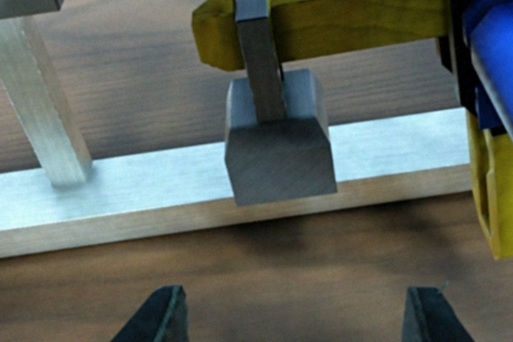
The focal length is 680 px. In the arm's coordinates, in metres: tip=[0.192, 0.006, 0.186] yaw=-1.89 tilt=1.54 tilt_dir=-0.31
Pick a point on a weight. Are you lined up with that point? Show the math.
Weight: pixel (293, 139)
Where the gripper would land, going straight down: below the picture
Offset right in the picture ≈ 0.000 m
Offset up in the picture ≈ 0.039 m
Picture right, in the arm's axes = (cos(yaw), sin(yaw)) = (cos(-1.89), sin(-1.89)) = (-0.314, -0.949)
Picture up, in the arm's axes = (-sin(yaw), cos(yaw)) = (0.949, -0.314)
Move = offset right * picture right + offset up * picture up = 0.000 * (-0.314, -0.949) + 0.039 * (0.949, -0.314) = (0.037, -0.012) m
Target = tip + move = (0.192, 0.006) + (0.037, -0.012) = (0.229, -0.006) m
Length of the move = sqrt(0.037^2 + (-0.012)^2) = 0.039 m
Lined up (within 0.02 m)? 0.039 >= 0.02, so no
